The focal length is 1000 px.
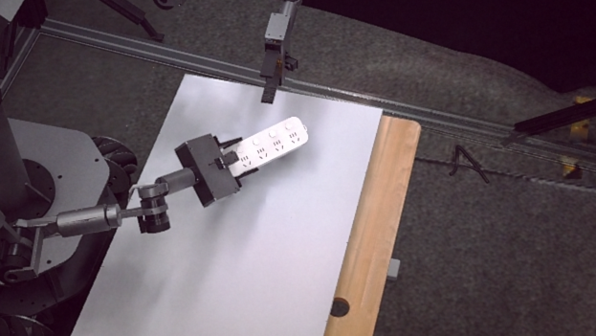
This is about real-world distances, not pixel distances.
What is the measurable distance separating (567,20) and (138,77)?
142.4 centimetres

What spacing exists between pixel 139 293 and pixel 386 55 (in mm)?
1616

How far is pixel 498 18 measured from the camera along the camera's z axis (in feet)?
10.98

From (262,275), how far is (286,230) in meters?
0.13

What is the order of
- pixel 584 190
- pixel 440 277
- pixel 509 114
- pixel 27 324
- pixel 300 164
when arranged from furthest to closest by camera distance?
pixel 509 114 → pixel 584 190 → pixel 440 277 → pixel 27 324 → pixel 300 164

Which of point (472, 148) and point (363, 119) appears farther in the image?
point (472, 148)

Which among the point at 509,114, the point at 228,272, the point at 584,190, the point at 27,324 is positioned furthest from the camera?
the point at 509,114

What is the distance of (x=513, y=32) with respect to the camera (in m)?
3.35

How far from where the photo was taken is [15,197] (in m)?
2.62

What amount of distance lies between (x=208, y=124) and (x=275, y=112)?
0.540 ft

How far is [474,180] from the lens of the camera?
3.11 metres

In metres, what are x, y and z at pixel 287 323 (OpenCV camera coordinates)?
(-0.022, 0.319, 2.068)

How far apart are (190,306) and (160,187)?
10.61 inches

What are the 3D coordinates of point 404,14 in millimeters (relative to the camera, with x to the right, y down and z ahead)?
(368, -530, 3475)

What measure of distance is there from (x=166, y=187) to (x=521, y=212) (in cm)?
137.0

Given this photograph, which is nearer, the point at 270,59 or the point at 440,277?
the point at 270,59

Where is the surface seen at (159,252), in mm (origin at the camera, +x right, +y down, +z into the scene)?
(-302, 183, 2181)

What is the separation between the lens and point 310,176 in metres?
2.31

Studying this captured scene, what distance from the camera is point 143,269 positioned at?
2.15 meters

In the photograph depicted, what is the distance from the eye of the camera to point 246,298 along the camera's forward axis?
2106mm

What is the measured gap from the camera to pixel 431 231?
299.0 cm

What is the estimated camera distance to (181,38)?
138.22 inches

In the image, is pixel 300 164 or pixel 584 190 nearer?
pixel 300 164
